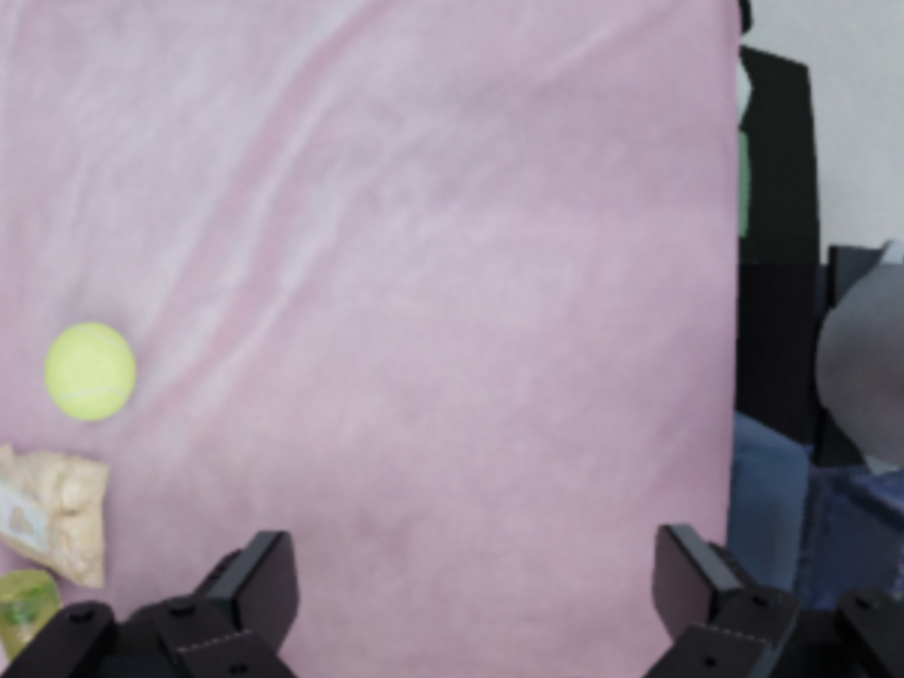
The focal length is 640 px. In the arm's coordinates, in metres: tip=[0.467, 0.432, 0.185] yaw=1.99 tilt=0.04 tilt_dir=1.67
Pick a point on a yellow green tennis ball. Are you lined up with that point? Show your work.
Yellow green tennis ball: at (88, 388)
Going straight down, the gripper lands at: (458, 375)
Error right in the image: about -0.237 m
Error up in the image: about 0.006 m, ignoring height (the point only appears below the landing spot because of the viewpoint)
Image right, in the arm's axes = (cos(yaw), sin(yaw)) = (cos(1.99), sin(1.99)) = (-0.407, 0.913)
Image up, in the arm's axes = (-sin(yaw), cos(yaw)) = (-0.913, -0.407)
Move = error right * image right + error up * image up = -0.237 * (-0.407, 0.913) + 0.006 * (-0.913, -0.407) = (0.091, -0.219) m
Target = tip + move = (0.467, 0.432) + (0.091, -0.219) = (0.558, 0.213) m
Distance to move = sqrt(0.091^2 + (-0.219)^2) = 0.237 m
Lined up (within 0.02 m)? 0.237 >= 0.02, so no
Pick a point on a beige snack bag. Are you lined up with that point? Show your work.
Beige snack bag: at (43, 490)
Going straight down, the gripper lands at: (458, 375)
Error right in the image: about -0.321 m
Error up in the image: about -0.078 m
Image right, in the arm's axes = (cos(yaw), sin(yaw)) = (cos(1.99), sin(1.99)) = (-0.407, 0.913)
Image up, in the arm's axes = (-sin(yaw), cos(yaw)) = (-0.913, -0.407)
Move = error right * image right + error up * image up = -0.321 * (-0.407, 0.913) + (-0.078) * (-0.913, -0.407) = (0.202, -0.261) m
Target = tip + move = (0.467, 0.432) + (0.202, -0.261) = (0.669, 0.171) m
Distance to move = sqrt(0.202^2 + (-0.261)^2) = 0.330 m
Lined up (within 0.02 m)? 0.330 >= 0.02, so no
